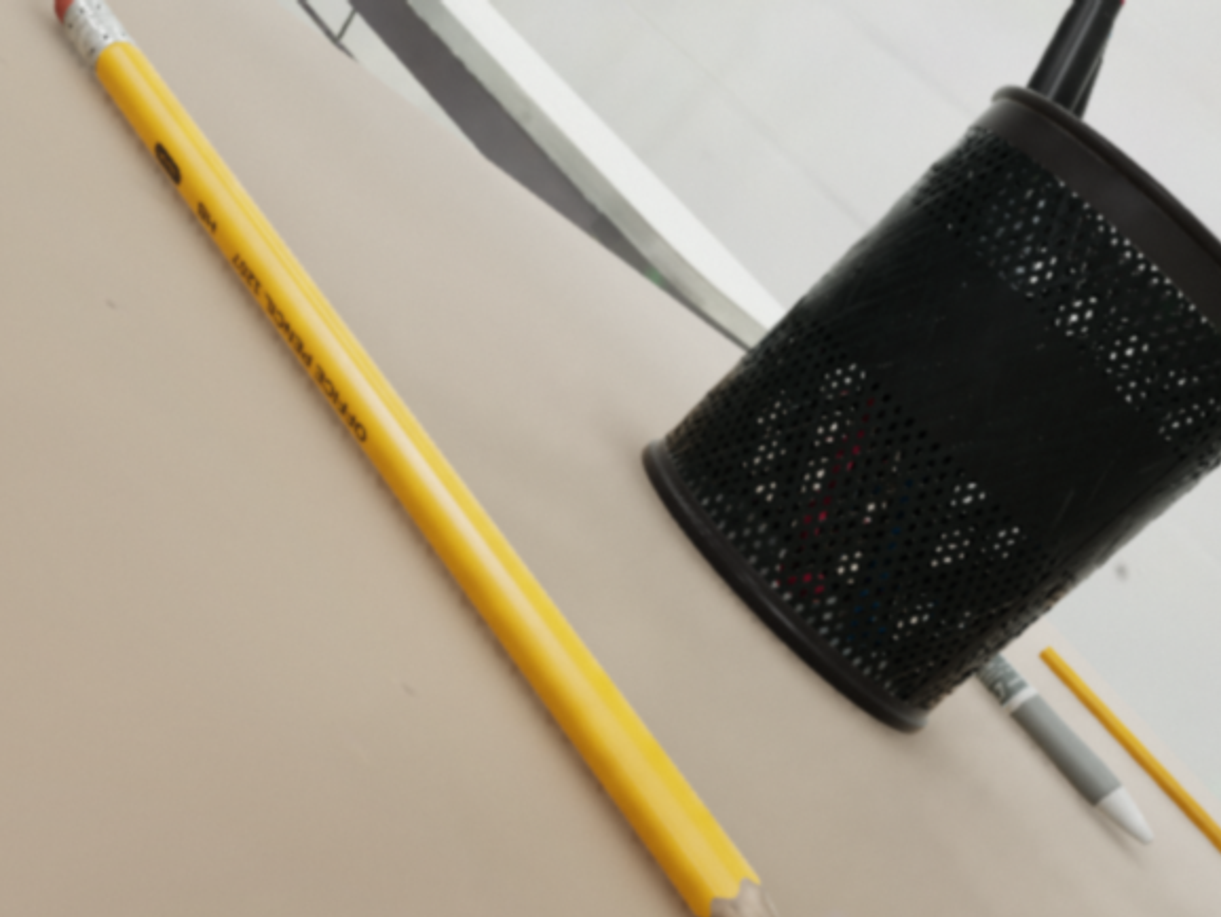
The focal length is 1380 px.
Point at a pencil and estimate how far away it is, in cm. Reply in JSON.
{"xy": [658, 791], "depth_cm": 13.9}
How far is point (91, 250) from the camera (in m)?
0.150
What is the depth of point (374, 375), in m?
0.166
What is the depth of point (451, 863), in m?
0.110
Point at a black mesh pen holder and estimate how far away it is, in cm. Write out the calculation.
Location: (1002, 417)
Opposite edges: (769, 628), (1188, 209)
Apparent size = √((1188 - 769)² + (628 - 209)²) = 593 px
Physical size ≈ 9.8 cm
Depth = focal length · physical size / apparent size = 1380 · 9.8 / 593 = 22.8 cm
